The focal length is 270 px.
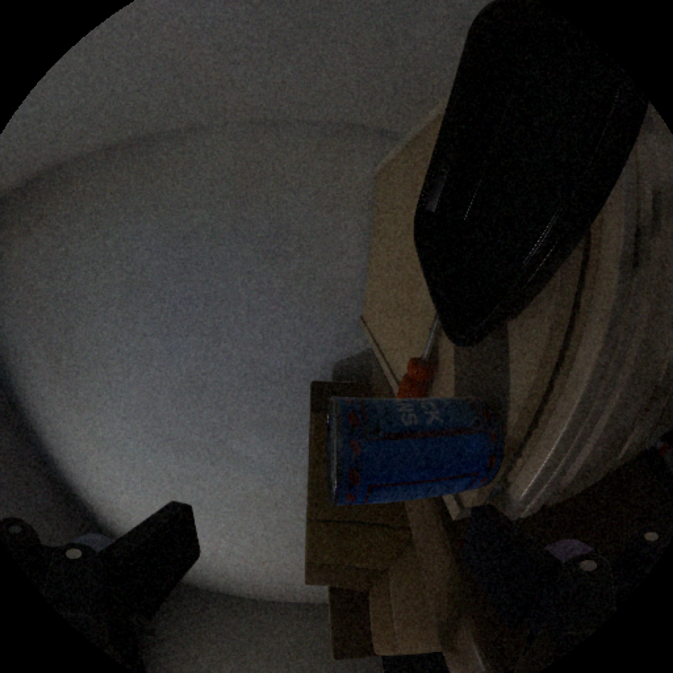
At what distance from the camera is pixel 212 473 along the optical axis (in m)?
0.97

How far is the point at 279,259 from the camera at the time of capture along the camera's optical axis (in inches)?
25.80

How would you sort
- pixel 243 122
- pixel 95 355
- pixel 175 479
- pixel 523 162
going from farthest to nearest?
pixel 175 479 > pixel 95 355 > pixel 243 122 > pixel 523 162

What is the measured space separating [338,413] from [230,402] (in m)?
0.78

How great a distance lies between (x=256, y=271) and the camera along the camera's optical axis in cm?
66.3

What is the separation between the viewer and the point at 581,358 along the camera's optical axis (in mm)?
119

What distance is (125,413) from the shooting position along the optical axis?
2.720 ft

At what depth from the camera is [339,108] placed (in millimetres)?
433

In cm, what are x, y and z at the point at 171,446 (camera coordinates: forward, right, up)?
(90.0, -67.5, -44.9)

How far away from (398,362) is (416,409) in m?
0.23

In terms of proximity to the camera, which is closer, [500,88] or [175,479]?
[500,88]

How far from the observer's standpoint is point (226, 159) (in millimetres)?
539

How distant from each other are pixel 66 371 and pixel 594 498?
1.67 m

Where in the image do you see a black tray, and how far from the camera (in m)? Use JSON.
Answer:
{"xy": [476, 217], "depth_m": 0.188}

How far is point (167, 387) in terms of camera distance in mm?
787

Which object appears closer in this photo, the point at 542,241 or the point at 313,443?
the point at 542,241

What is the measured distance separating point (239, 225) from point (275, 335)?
1.029ft

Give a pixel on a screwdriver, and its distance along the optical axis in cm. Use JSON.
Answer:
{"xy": [414, 388], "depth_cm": 26.4}

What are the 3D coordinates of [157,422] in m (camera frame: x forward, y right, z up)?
(0.849, -0.694, -0.333)

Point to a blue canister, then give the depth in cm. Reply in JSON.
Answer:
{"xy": [413, 443], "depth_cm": 14.1}
